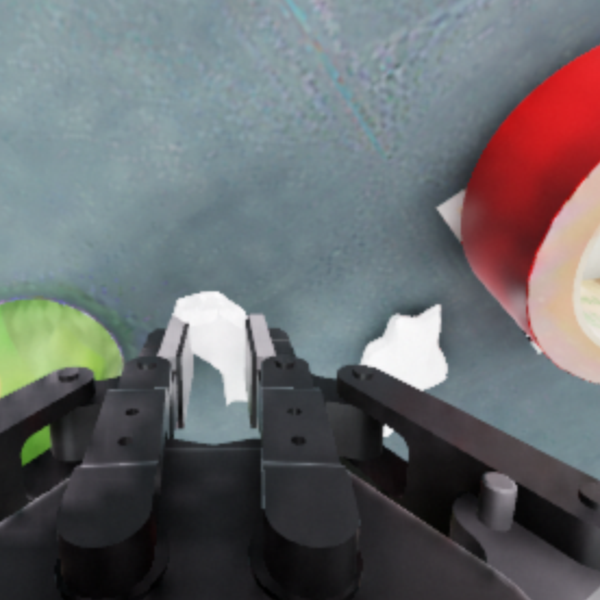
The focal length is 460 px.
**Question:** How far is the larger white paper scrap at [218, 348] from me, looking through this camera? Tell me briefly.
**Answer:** Maybe 5.9 inches.

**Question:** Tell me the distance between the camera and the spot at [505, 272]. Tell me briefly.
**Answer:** 6.2 inches from the camera.

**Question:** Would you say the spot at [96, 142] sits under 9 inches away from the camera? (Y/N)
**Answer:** Y.

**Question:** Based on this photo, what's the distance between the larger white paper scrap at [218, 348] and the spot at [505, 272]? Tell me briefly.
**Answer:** roughly 3.7 inches

